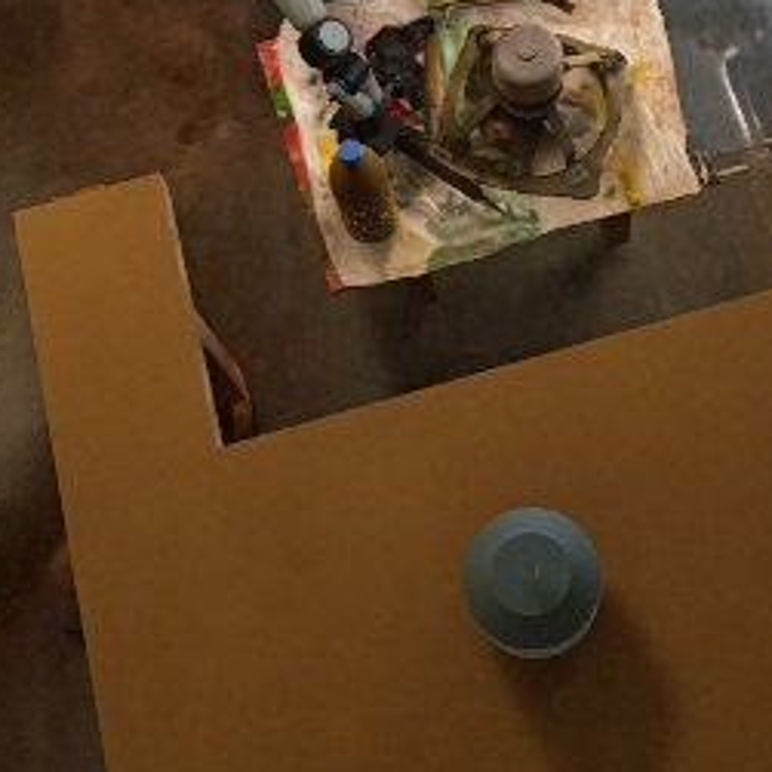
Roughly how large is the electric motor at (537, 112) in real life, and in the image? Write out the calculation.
Real size: about 29.0 cm
Endpoints: (446, 83), (616, 138)
Size in pixels = sqrt((616 - 446)^2 + (138 - 83)^2) = 179 px
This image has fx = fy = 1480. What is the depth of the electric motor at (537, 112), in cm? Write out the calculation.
Distance from the camera = focal length * real size / size in pixels = 1480 * 29.0 / 179 = 239.8 cm
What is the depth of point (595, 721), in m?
1.55
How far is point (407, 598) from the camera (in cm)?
160.4
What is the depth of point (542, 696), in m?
1.56
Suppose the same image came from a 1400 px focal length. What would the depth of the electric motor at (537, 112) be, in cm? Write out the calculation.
Distance from the camera = focal length * real size / size in pixels = 1400 * 29.0 / 179 = 226.8 cm
